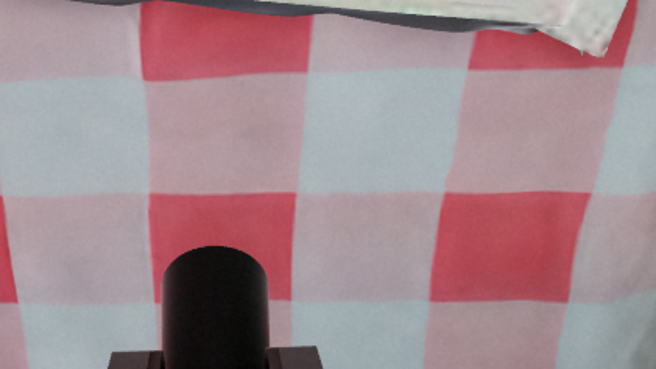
Measured in 3D, the distance from point (x=366, y=172) to point (x=539, y=341) is 0.085 metres.
The range from the camera to point (x=438, y=136) is 0.320 metres.
Measured in 3D, the distance from point (x=92, y=279) to point (x=377, y=123) is 0.096 metres.
Of point (x=539, y=341) and point (x=377, y=123), the lower depth value goes to point (x=377, y=123).
The distance separating point (x=438, y=136) and point (x=119, y=318) is roughly 0.110 metres.
From the viewpoint of this photo, point (x=366, y=172) is 0.325 metres away.
